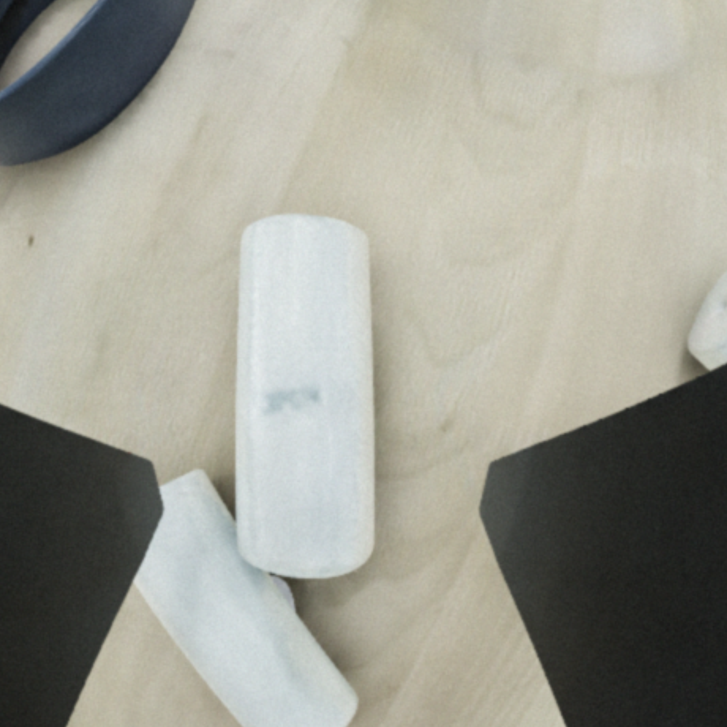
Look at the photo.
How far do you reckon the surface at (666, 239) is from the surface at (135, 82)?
19.3 centimetres
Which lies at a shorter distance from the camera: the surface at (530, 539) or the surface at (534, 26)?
the surface at (530, 539)
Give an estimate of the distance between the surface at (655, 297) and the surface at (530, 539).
9.7 centimetres
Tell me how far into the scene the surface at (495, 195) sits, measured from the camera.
12.4 centimetres
